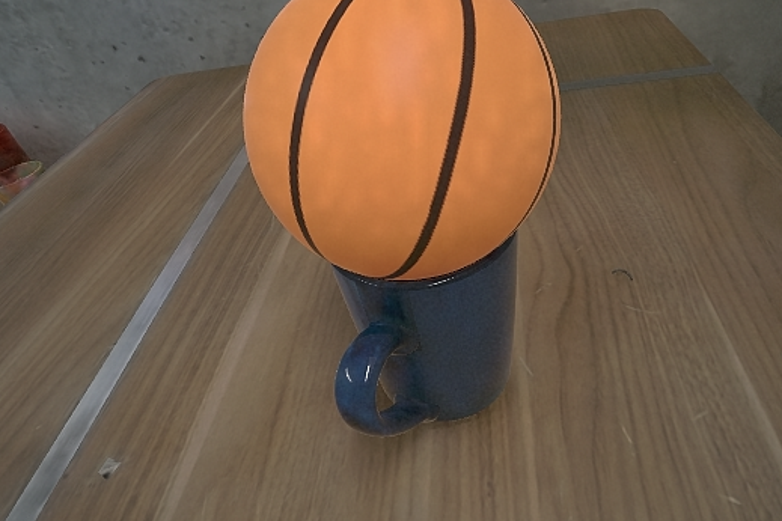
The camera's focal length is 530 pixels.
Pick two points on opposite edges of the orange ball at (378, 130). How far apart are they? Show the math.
Actual size ≈ 10.2 cm
Opposite edges: (244, 130), (560, 130)
Apparent size = 560 − 244 = 316 px
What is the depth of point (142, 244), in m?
0.45
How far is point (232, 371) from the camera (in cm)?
32.3
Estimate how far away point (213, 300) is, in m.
0.38
